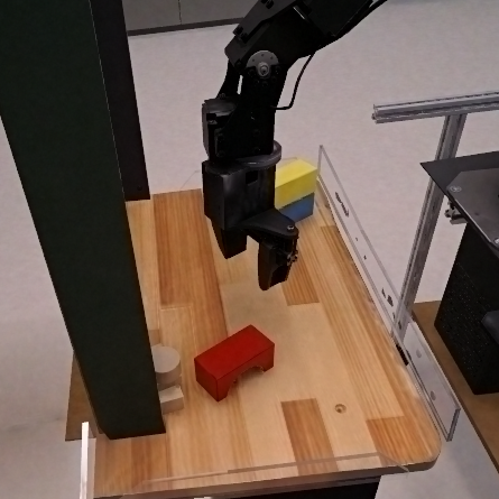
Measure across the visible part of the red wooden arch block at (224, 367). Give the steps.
Physical span ≈ 6.7 cm
Endpoints: (199, 384), (269, 339)
Span in pixels = sqrt((269 - 199)^2 + (384 - 339)^2) = 83 px
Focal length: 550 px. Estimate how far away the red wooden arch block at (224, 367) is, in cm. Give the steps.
Distance from the camera = focal length * physical span / span in pixels = 550 * 6.7 / 83 = 44.4 cm
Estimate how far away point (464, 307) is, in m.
0.849
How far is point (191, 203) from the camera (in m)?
0.654
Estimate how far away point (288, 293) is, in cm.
52.6
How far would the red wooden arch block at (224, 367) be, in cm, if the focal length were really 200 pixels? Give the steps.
Distance from the camera = focal length * physical span / span in pixels = 200 * 6.7 / 83 = 16.1 cm
